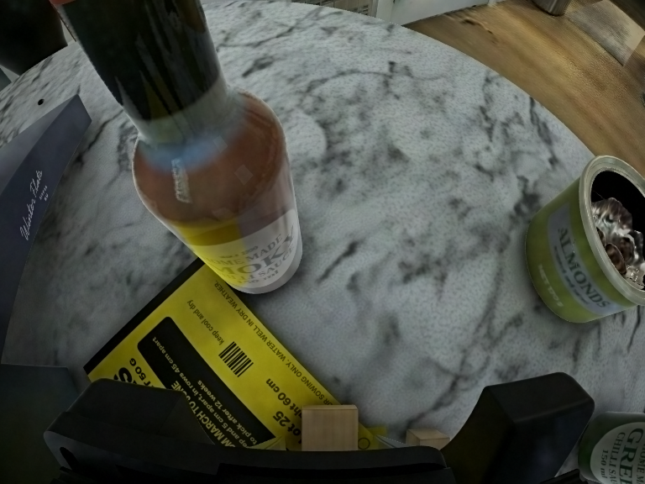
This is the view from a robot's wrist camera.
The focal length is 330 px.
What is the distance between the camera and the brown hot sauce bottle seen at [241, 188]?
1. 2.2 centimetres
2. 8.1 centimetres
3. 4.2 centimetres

2

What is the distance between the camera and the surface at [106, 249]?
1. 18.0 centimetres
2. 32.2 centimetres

1

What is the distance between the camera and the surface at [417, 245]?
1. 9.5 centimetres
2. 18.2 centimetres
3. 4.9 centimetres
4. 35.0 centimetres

2

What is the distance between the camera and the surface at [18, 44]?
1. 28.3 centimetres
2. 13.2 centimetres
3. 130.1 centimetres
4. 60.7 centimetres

1

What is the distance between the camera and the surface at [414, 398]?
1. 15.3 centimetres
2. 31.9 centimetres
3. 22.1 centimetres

1

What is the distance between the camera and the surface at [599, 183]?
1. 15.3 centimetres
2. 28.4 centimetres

1

